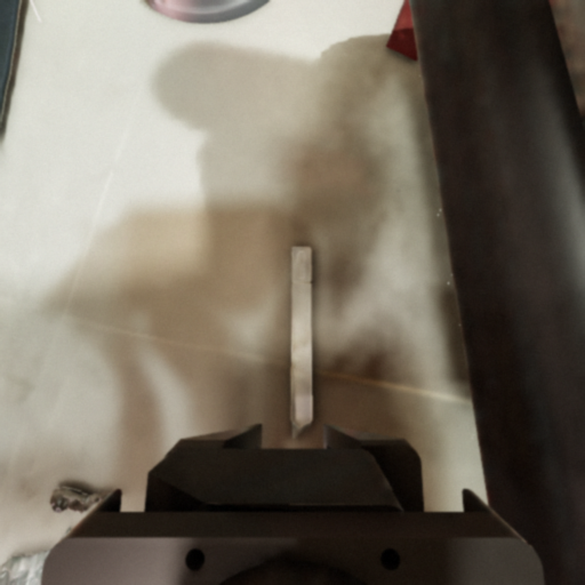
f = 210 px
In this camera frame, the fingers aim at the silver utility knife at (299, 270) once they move up.
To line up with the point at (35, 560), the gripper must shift left.
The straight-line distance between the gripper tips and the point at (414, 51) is forty centimetres.
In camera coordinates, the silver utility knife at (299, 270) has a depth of twenty centimetres.
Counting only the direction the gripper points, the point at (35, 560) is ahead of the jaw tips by four centimetres.
